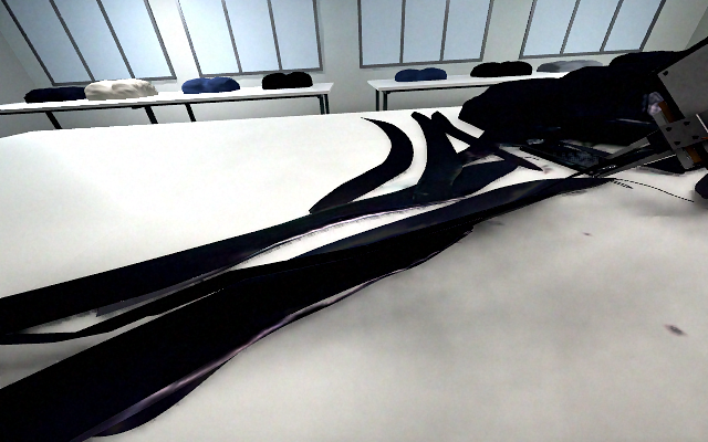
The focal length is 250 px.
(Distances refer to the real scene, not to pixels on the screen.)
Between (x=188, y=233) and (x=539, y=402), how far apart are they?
1.325ft

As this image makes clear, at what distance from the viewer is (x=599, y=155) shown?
1.646 feet

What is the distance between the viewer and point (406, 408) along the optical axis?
0.518 ft

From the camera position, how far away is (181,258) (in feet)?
0.960

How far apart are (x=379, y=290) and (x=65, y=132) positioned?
1.589m

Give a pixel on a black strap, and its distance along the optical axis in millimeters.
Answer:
(135, 315), 187 millimeters

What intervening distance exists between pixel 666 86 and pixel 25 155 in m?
1.429

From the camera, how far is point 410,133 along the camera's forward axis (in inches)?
30.01

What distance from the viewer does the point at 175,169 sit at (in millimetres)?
578

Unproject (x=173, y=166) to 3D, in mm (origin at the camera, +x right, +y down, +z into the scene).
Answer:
(-436, -132, 600)

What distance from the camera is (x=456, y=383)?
0.168 m

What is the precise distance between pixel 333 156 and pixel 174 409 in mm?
527

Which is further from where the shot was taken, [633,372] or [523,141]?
[523,141]

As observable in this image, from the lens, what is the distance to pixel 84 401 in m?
0.167

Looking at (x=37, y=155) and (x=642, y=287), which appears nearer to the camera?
(x=642, y=287)

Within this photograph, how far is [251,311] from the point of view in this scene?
22.3cm

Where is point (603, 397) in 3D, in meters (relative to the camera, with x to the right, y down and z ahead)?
(0.158, 0.112, 0.158)

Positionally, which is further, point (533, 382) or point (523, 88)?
point (523, 88)
